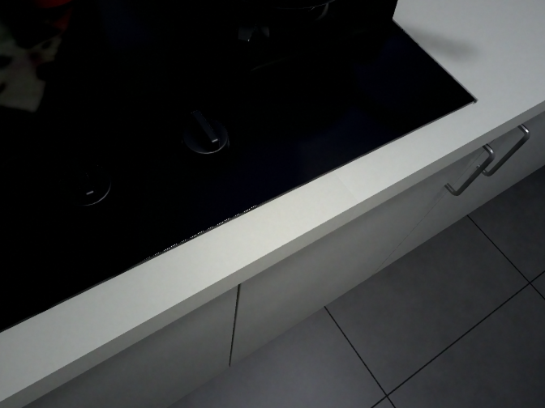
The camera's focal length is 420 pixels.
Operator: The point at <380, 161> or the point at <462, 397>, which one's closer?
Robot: The point at <380, 161>
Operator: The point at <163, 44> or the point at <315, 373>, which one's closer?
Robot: The point at <163, 44>
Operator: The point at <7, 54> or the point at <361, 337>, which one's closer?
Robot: The point at <7, 54>
